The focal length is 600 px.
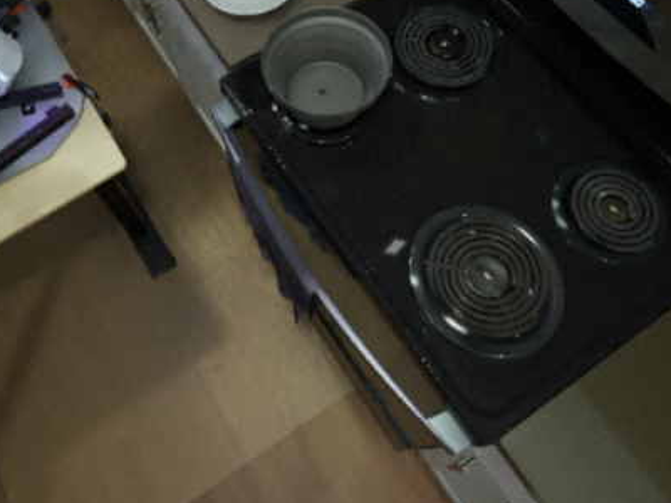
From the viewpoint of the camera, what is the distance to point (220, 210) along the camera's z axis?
198.0 cm

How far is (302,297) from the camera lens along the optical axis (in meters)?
1.126

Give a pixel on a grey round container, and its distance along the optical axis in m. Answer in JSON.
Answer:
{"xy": [314, 56], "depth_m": 1.076}

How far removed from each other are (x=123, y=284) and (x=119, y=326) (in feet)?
0.428

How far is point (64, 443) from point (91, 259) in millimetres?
541

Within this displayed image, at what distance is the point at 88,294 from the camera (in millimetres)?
1879

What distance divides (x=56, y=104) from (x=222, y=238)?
2.778 ft

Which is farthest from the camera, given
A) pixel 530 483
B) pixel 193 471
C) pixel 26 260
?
pixel 26 260

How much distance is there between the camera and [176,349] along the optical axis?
6.050 ft

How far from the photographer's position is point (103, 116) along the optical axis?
122.2cm

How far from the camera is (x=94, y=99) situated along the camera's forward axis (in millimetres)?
1167

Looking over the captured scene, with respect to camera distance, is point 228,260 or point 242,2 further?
point 228,260

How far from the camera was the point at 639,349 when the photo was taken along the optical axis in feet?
3.198

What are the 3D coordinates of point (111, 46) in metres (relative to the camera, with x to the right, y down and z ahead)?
(-0.860, -0.784, 2.155)

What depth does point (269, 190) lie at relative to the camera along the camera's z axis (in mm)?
1305

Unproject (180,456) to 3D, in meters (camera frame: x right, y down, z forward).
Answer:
(-0.443, 0.565, 1.761)

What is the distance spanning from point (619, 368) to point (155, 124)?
1.647m

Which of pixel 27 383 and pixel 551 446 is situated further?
pixel 27 383
